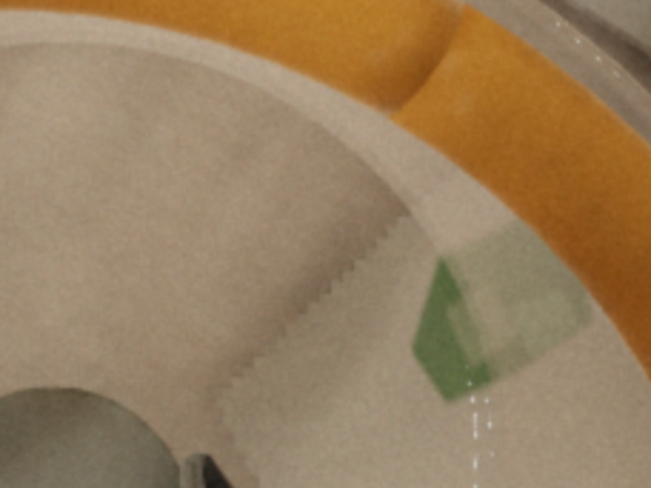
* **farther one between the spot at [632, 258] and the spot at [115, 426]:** the spot at [115, 426]
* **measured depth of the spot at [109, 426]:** 104 millimeters
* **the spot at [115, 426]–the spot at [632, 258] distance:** 64 millimeters
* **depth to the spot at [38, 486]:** 101 millimeters
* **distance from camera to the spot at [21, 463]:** 101 millimeters
